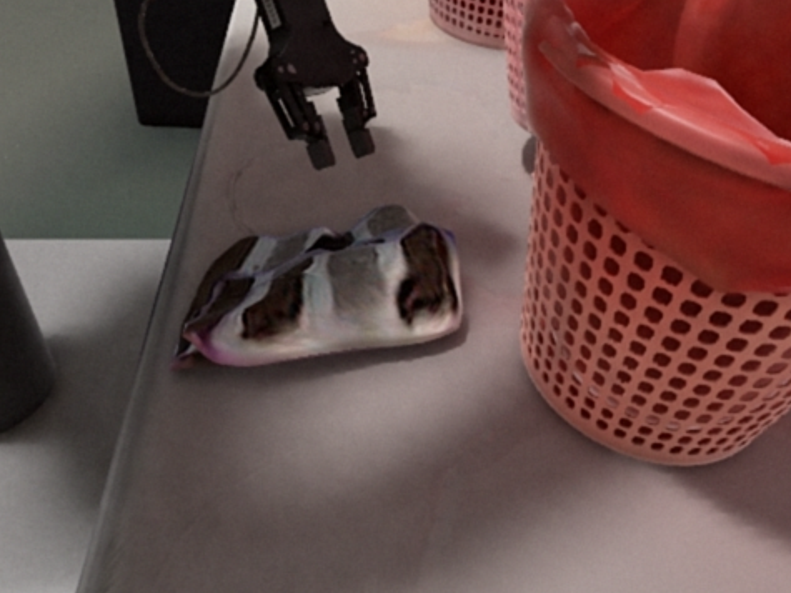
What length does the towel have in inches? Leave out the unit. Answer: 8
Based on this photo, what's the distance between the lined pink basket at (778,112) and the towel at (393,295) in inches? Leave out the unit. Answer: 12
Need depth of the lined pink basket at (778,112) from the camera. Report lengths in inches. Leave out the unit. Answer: 19
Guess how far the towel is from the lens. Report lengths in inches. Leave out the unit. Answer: 19
